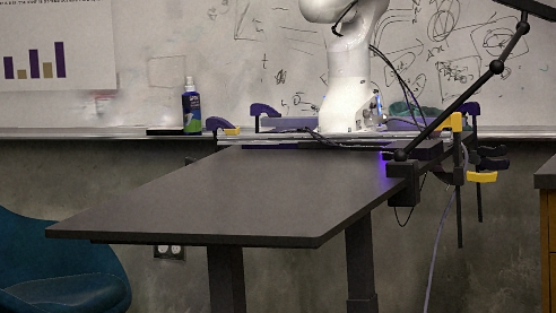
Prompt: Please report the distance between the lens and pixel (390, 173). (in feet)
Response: Approx. 11.0 feet.

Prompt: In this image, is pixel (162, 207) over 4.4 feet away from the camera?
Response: Yes.

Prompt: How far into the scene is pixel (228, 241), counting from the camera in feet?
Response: Approx. 9.5 feet.

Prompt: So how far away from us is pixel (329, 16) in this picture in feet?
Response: Approx. 12.6 feet.

